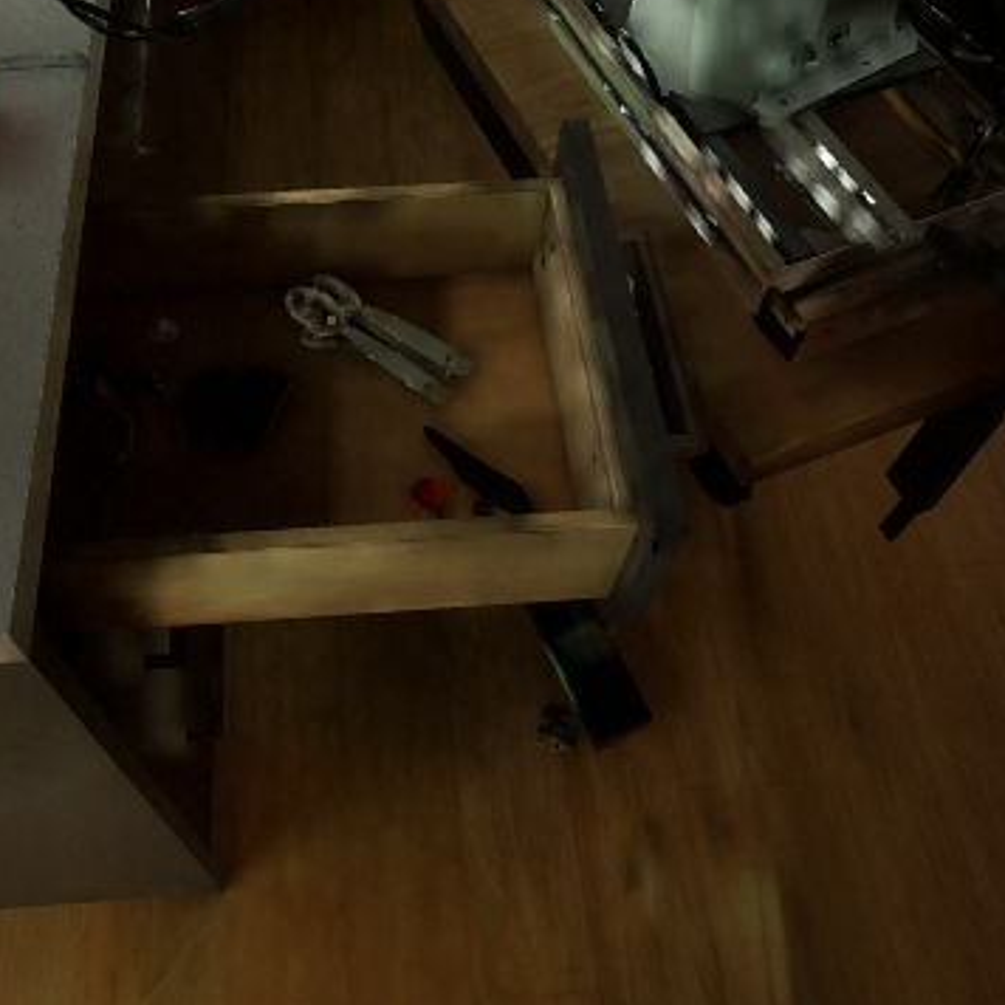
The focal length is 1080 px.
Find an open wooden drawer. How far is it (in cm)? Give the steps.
Location: (580, 337)
Edge pixels: (90, 376), (688, 376)
Apparent size = 688 - 90 = 598 px
Actual size: about 40.9 cm
Distance from the camera = focal length * actual size / apparent size = 1080 * 40.9 / 598 = 73.9 cm
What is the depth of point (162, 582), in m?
0.62
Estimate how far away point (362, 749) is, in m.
1.35
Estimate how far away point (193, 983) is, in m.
1.21
